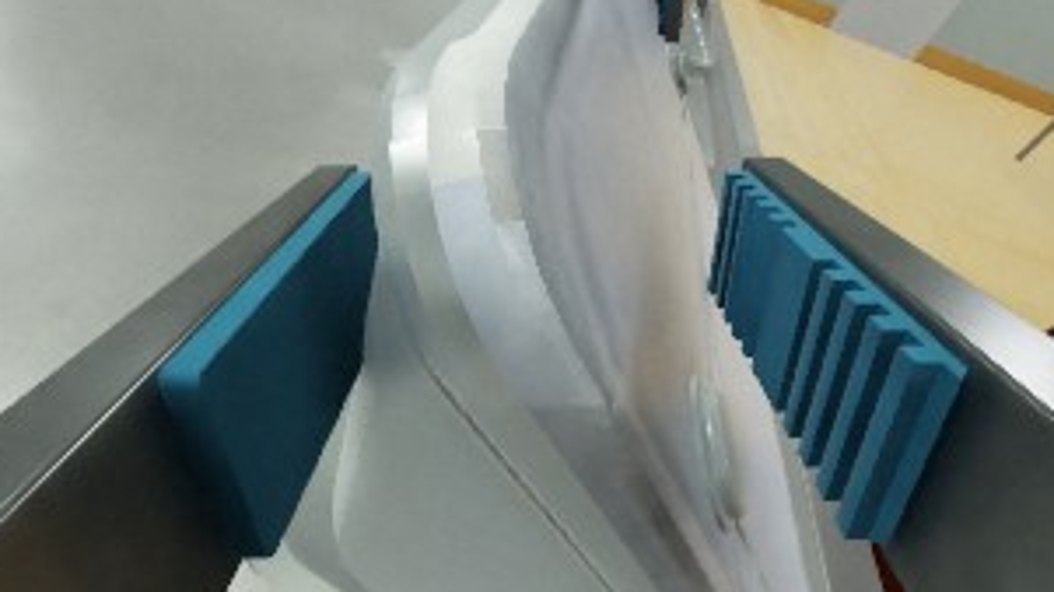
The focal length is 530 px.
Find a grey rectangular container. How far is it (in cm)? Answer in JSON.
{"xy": [558, 222], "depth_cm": 5.0}
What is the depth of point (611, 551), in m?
0.07
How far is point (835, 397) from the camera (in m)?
0.05
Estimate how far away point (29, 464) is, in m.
0.03
